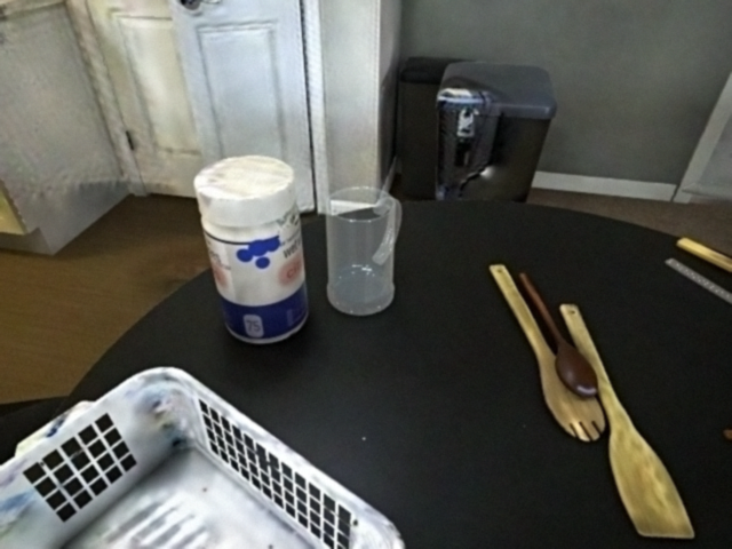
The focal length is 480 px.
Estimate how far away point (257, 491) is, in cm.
44.0
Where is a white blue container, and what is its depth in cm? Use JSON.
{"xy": [257, 263], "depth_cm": 53.0}
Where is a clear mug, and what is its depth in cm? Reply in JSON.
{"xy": [370, 233], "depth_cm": 57.4}
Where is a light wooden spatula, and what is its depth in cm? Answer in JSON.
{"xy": [651, 507], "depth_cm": 44.3}
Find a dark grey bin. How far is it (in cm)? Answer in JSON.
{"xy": [493, 106], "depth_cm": 159.8}
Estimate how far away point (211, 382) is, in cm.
56.0
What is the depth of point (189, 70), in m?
1.75
